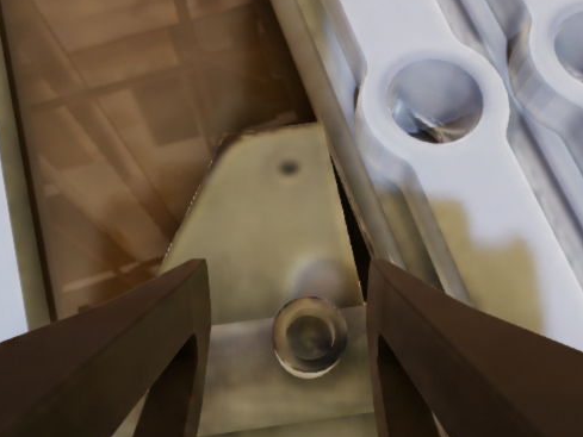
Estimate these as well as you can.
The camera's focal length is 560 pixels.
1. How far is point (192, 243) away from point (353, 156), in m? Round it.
0.05 meters
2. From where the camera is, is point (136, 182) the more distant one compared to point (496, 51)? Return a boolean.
True
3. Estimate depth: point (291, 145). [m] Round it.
0.15 meters
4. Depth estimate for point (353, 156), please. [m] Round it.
0.15 meters
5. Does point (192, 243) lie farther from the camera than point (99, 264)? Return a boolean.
False
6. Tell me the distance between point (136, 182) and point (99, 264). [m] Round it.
0.03 meters
